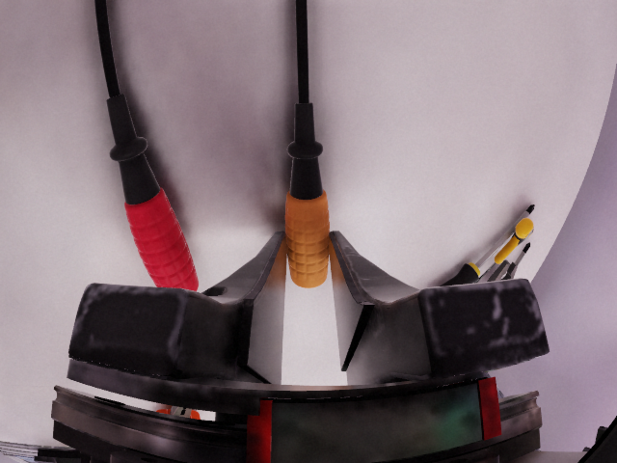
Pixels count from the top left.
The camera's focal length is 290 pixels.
<question>Which is further off, the spot at column 47, row 195 or the spot at column 532, row 137?</question>
<answer>the spot at column 532, row 137</answer>
<question>The spot at column 454, row 346 from the red ribbed handle at pixel column 172, row 270, distance?</question>
<answer>roughly 4.6 inches</answer>
<question>How far away does the red ribbed handle at pixel column 172, row 270 sit from the point where this was shot?</question>
<answer>roughly 4.7 inches</answer>
<question>So how far away from us is the spot at column 315, row 208 in this picture?</question>
<answer>roughly 5.2 inches</answer>
<question>Which of the spot at column 122, row 19 or the spot at column 283, row 162 is the shorter distance from the camera?</question>
<answer>the spot at column 122, row 19</answer>
<question>What is the distance between the camera and the spot at column 453, row 274?</question>
<answer>roughly 10.3 inches</answer>
<question>How far off is the spot at column 454, row 346 from whoever took this picture?</question>
<answer>roughly 1.2 inches</answer>
<question>Measure the spot at column 47, row 195 to the spot at column 532, row 137, straight line.</question>
<answer>roughly 13.0 inches</answer>
